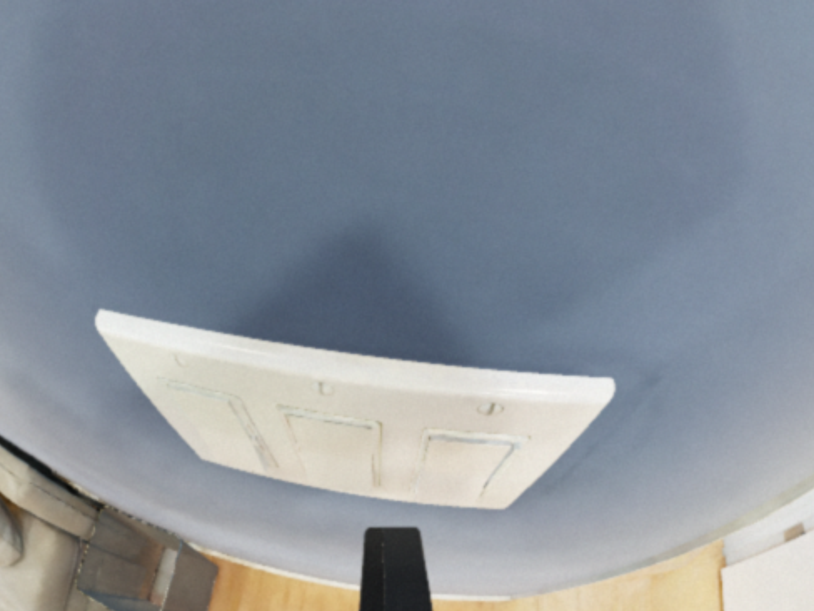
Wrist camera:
In the end effector frame, the vertical misalignment between the approach axis and the wall light switch at pixel x=482, y=401 is 0.03 m up.
Aiming the tool tip at point x=613, y=381 without moving forward requires 0.06 m to the right and 0.03 m up.
The distance between the lens and the light switch rocker at pixel x=232, y=443 is 0.15 m.
The light switch rocker at pixel x=232, y=443 lies to the gripper's left.
To line the gripper up with point x=576, y=388, it should move 0.05 m to the right and 0.03 m up.
Moving straight along its axis, the tool tip reaches the level of the wall light switch at pixel x=482, y=401 after 0.03 m.
Distance from the fingertips to point x=502, y=498: 0.11 m.
The forward offset of point x=613, y=381 from the gripper's fingertips along the gripper's axis is 0.02 m.
